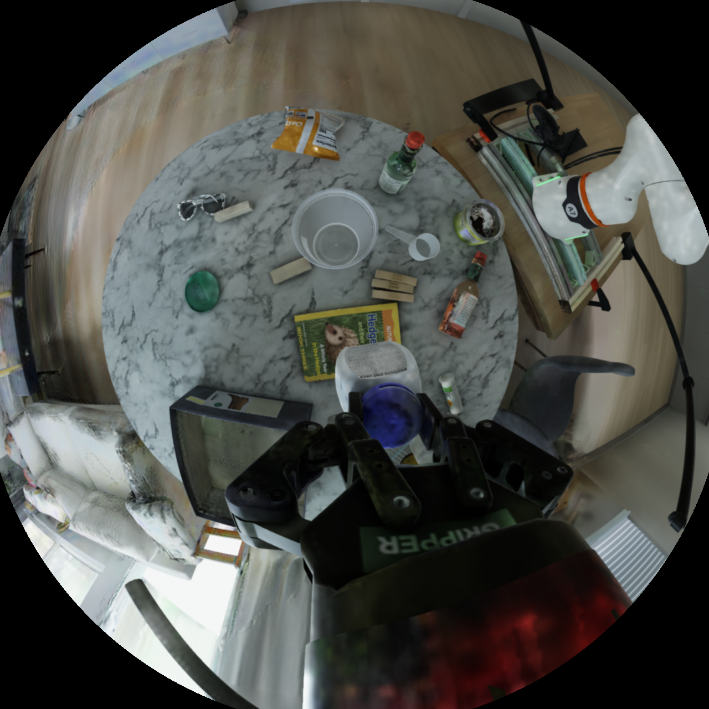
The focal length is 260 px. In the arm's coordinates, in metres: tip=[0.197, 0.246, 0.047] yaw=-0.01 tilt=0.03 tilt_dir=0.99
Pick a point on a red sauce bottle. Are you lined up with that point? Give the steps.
Red sauce bottle: pixel (467, 299)
Going straight down, the gripper lands at: (368, 361)
Gap right in the image ≈ 0.199 m
Gap up in the image ≈ 0.077 m
Image right, in the arm's axes = (cos(yaw), sin(yaw)) = (cos(-0.01), sin(-0.01)) = (1.000, -0.010)
Image up, in the arm's axes = (-sin(yaw), cos(yaw)) = (0.010, 1.000)
Move = gap right * image right + gap up * image up = 0.199 * (1.000, -0.010) + 0.077 * (0.010, 1.000) = (0.200, 0.075) m
New position = tip + move = (0.197, 0.246) + (0.200, 0.075) = (0.397, 0.321) m
Distance to move = sqrt(0.200^2 + 0.075^2) = 0.214 m
Lined up (within 0.02 m)? 0.214 >= 0.02, so no
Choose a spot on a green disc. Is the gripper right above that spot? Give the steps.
Green disc: pixel (209, 290)
Going straight down, the gripper lands at: (368, 361)
Gap right in the image ≈ -0.294 m
Gap up in the image ≈ 0.074 m
Image right, in the arm's axes = (cos(yaw), sin(yaw)) = (cos(-0.01), sin(-0.01)) = (1.000, -0.010)
Image up, in the arm's axes = (-sin(yaw), cos(yaw)) = (0.010, 1.000)
Move = gap right * image right + gap up * image up = -0.294 * (1.000, -0.010) + 0.074 * (0.010, 1.000) = (-0.293, 0.077) m
New position = tip + move = (0.197, 0.246) + (-0.293, 0.077) = (-0.096, 0.323) m
Distance to move = sqrt((-0.293)^2 + 0.077^2) = 0.303 m
Lined up (within 0.02 m)? 0.303 >= 0.02, so no
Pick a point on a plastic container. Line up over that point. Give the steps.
Plastic container: pixel (333, 224)
Going straight down, the gripper lands at: (368, 361)
Gap right in the image ≈ -0.052 m
Gap up in the image ≈ 0.199 m
Image right, in the arm's axes = (cos(yaw), sin(yaw)) = (cos(-0.01), sin(-0.01)) = (1.000, -0.010)
Image up, in the arm's axes = (-sin(yaw), cos(yaw)) = (0.010, 1.000)
Move = gap right * image right + gap up * image up = -0.052 * (1.000, -0.010) + 0.199 * (0.010, 1.000) = (-0.050, 0.200) m
New position = tip + move = (0.197, 0.246) + (-0.050, 0.200) = (0.147, 0.446) m
Distance to move = sqrt((-0.050)^2 + 0.200^2) = 0.206 m
Lined up before moving (within 0.02 m)? 0.206 >= 0.02, so no
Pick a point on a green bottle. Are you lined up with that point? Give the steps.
Green bottle: pixel (391, 182)
Going straight down, the gripper lands at: (368, 361)
Gap right in the image ≈ 0.043 m
Gap up in the image ≈ 0.269 m
Image right, in the arm's axes = (cos(yaw), sin(yaw)) = (cos(-0.01), sin(-0.01)) = (1.000, -0.010)
Image up, in the arm's axes = (-sin(yaw), cos(yaw)) = (0.010, 1.000)
Move = gap right * image right + gap up * image up = 0.043 * (1.000, -0.010) + 0.269 * (0.010, 1.000) = (0.046, 0.269) m
New position = tip + move = (0.197, 0.246) + (0.046, 0.269) = (0.243, 0.515) m
Distance to move = sqrt(0.046^2 + 0.269^2) = 0.273 m
Lined up (within 0.02 m)? 0.273 >= 0.02, so no
